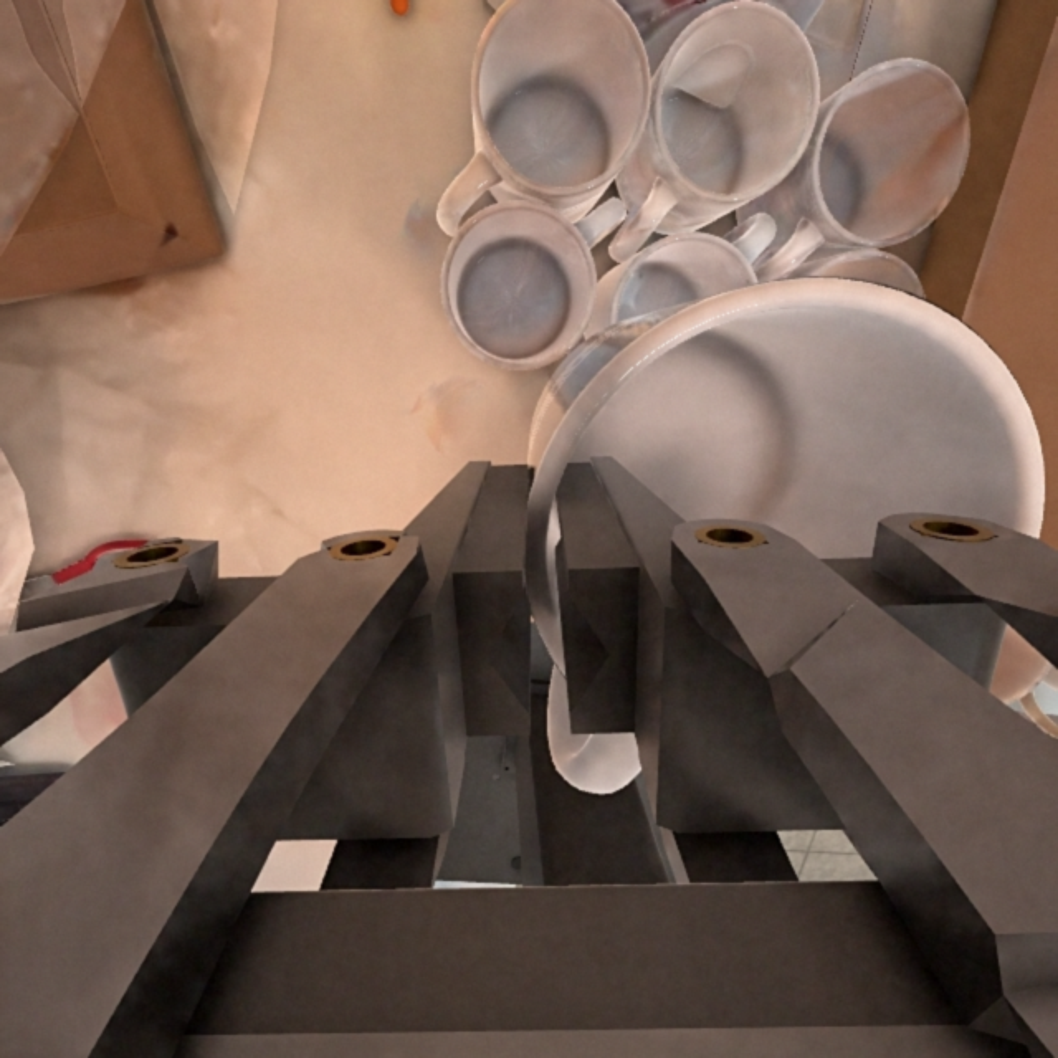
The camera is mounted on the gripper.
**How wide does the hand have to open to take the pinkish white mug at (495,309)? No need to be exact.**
roughly 8 centimetres

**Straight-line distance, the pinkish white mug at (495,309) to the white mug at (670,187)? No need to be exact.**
About 13 centimetres apart.

